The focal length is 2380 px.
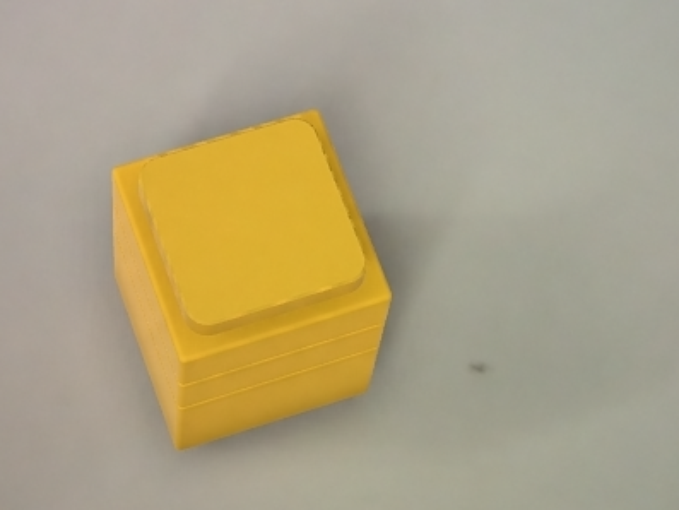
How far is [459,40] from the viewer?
1.305ft

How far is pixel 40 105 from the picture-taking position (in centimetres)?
38.7

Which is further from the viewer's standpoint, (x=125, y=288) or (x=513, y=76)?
(x=513, y=76)

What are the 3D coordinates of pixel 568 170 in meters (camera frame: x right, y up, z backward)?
(0.038, 0.014, -0.390)

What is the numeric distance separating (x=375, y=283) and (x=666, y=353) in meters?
0.063

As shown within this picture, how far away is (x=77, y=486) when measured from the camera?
362 mm

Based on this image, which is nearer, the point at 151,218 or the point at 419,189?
the point at 151,218

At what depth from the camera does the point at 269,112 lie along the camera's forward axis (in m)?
0.390

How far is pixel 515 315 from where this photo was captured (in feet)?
1.242

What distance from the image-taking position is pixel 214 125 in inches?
15.27

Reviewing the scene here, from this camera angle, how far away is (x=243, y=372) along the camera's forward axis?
342 millimetres

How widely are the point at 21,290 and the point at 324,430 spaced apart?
0.173 ft

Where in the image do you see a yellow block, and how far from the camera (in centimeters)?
[242,264], 33.2 centimeters

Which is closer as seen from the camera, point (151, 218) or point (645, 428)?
point (151, 218)

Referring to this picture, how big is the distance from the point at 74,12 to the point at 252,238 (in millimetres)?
78

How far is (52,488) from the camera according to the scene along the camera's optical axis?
36.1 centimetres

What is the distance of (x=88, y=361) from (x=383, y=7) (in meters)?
0.080

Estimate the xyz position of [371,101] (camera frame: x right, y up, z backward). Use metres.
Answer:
(0.005, 0.025, -0.392)
